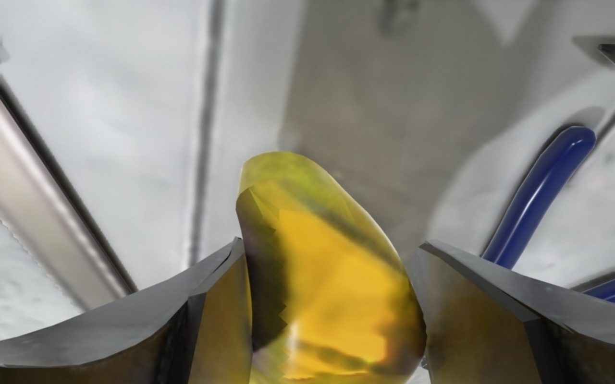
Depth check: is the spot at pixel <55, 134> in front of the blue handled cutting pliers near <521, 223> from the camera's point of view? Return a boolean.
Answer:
true
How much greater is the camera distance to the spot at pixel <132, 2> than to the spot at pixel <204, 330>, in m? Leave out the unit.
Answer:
0.032
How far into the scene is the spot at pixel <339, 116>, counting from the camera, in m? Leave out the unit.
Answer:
0.118
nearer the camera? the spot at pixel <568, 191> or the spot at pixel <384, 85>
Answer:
spot at pixel <384, 85>
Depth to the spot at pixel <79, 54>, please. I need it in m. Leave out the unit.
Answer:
0.103
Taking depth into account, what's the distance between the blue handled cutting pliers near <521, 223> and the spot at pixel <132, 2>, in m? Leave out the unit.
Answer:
0.109
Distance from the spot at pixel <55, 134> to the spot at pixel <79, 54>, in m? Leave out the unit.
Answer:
0.023
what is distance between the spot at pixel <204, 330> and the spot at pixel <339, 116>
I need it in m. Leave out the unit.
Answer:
0.067
